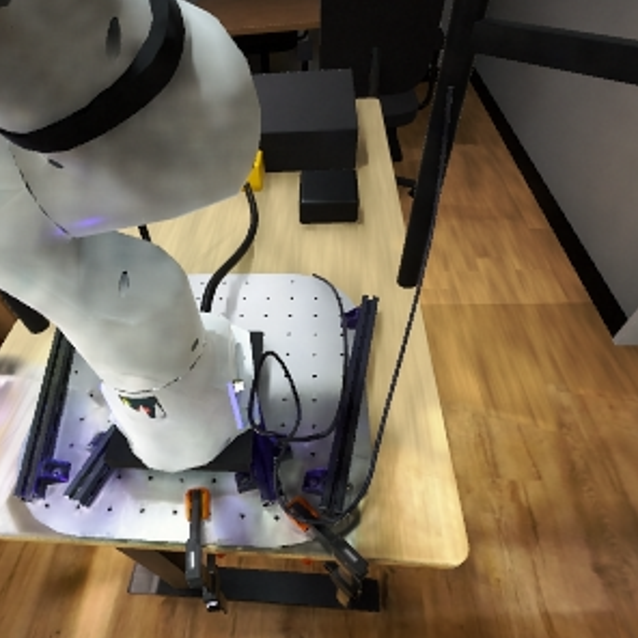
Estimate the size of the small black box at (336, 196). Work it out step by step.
True span: about 11.3 cm
Edges: (300, 196), (359, 196)
Span in the image = 359 - 300 = 59 px
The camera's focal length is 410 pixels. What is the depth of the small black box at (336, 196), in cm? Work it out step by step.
Distance from the camera = focal length * true span / span in the image = 410 * 11.3 / 59 = 78.5 cm
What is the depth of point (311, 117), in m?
0.91
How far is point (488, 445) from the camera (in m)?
1.37
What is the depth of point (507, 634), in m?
1.05
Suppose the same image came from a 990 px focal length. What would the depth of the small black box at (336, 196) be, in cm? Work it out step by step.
Distance from the camera = focal length * true span / span in the image = 990 * 11.3 / 59 = 189.6 cm
